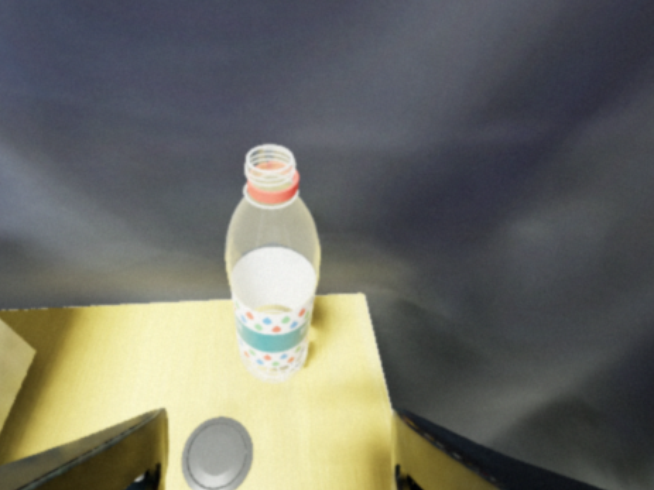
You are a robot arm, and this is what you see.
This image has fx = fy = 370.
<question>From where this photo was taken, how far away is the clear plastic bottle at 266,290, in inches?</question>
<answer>9.0</answer>
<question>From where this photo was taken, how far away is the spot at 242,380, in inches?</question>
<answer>13.3</answer>
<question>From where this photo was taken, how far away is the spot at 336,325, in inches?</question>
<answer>15.3</answer>
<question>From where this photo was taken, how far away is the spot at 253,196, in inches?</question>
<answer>7.9</answer>
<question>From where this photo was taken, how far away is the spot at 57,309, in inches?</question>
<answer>14.3</answer>
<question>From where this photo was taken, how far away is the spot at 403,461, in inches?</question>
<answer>3.0</answer>
